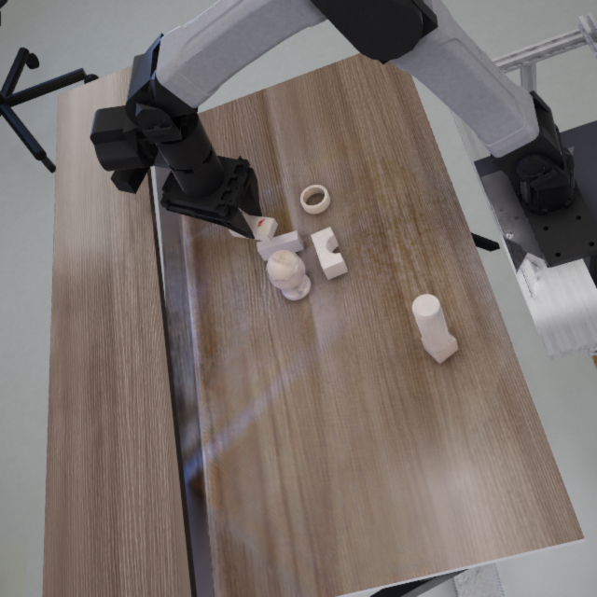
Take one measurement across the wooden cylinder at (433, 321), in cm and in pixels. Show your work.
Actual size ~ 2.9 cm
Edge pixels: (418, 327), (443, 318)
Apparent size = sqrt((443 - 418)**2 + (327 - 318)**2) = 27 px
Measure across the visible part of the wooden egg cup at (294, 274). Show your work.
Actual size ~ 4.3 cm
Edge pixels: (278, 287), (304, 268)
Apparent size = sqrt((304 - 278)**2 + (287 - 268)**2) = 32 px
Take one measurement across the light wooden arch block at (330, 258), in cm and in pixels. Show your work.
Actual size ~ 6.8 cm
Edge pixels: (320, 230), (337, 275)
Apparent size = sqrt((337 - 320)**2 + (275 - 230)**2) = 48 px
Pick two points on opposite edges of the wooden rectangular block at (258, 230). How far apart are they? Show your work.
Actual size ~ 3.1 cm
Edge pixels: (257, 239), (260, 216)
Apparent size = sqrt((260 - 257)**2 + (239 - 216)**2) = 23 px
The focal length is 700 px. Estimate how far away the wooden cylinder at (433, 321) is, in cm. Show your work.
Depth = focal length * actual size / apparent size = 700 * 2.9 / 27 = 75.2 cm
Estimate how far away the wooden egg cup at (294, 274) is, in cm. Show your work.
Depth = focal length * actual size / apparent size = 700 * 4.3 / 32 = 94.1 cm
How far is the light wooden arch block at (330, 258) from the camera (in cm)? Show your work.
Depth = focal length * actual size / apparent size = 700 * 6.8 / 48 = 99.2 cm
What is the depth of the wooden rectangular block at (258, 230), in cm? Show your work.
Depth = focal length * actual size / apparent size = 700 * 3.1 / 23 = 94.3 cm
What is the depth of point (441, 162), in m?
0.990
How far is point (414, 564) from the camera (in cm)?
74.9
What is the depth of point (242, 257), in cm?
101.9
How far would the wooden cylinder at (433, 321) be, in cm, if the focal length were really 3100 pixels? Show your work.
Depth = focal length * actual size / apparent size = 3100 * 2.9 / 27 = 333.0 cm
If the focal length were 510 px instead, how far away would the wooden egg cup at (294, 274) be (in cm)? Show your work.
Depth = focal length * actual size / apparent size = 510 * 4.3 / 32 = 68.5 cm
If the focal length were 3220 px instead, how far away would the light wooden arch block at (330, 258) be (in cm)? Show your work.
Depth = focal length * actual size / apparent size = 3220 * 6.8 / 48 = 456.2 cm
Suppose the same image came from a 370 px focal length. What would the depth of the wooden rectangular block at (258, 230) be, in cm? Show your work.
Depth = focal length * actual size / apparent size = 370 * 3.1 / 23 = 49.9 cm
